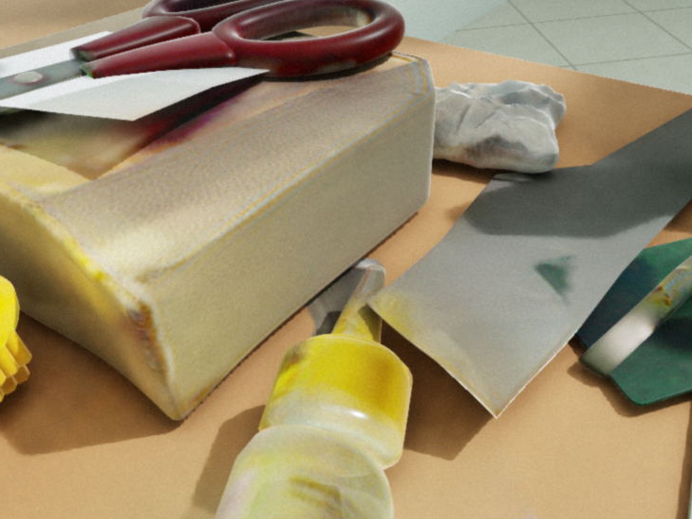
- What's the depth of the white paper slip seen at [164, 92] in this frame?
[A] 27 centimeters [B] 19 centimeters
- [B] 19 centimeters
- Where along the depth axis is the long scissors seen at [193, 23], counting from the camera?
[A] 25 centimeters [B] 38 centimeters
- [A] 25 centimeters
- Would you say the spot at pixel [35, 509] is behind the spot at pixel [616, 327], depth-wise, from the camera's view?
[A] No [B] Yes
- [A] No
- Distance from camera: which is greater, the spot at pixel [176, 186] or the spot at pixel [289, 394]?
[A] the spot at pixel [289, 394] [B] the spot at pixel [176, 186]
- [B] the spot at pixel [176, 186]
- Which would the camera see as farther away: the flat grey sheet seen at [519, 320] or the spot at pixel [158, 293]?
[A] the flat grey sheet seen at [519, 320] [B] the spot at pixel [158, 293]
- [A] the flat grey sheet seen at [519, 320]
- Report the depth value at the spot at pixel [24, 150].
[A] 31 centimeters [B] 19 centimeters [C] 7 centimeters [D] 12 centimeters
- [B] 19 centimeters
- How much distance separates the camera from the spot at pixel [58, 458]?
[A] 116 centimeters [B] 16 centimeters [C] 60 centimeters [D] 31 centimeters
- [B] 16 centimeters
- Give the 3D distance separating the spot at pixel [176, 186] and the flat grey sheet seen at [519, 320].
[A] 5 centimeters [B] 9 centimeters
- [B] 9 centimeters
